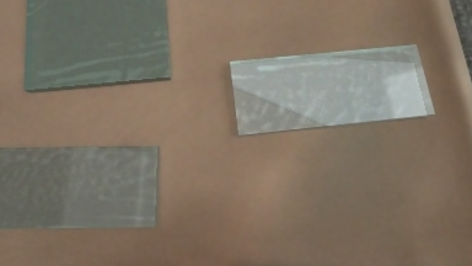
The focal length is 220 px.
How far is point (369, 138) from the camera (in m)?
0.081
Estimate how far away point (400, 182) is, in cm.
7.9
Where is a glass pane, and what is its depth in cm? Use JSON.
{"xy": [92, 48], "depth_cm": 8.3}
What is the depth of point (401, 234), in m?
0.076
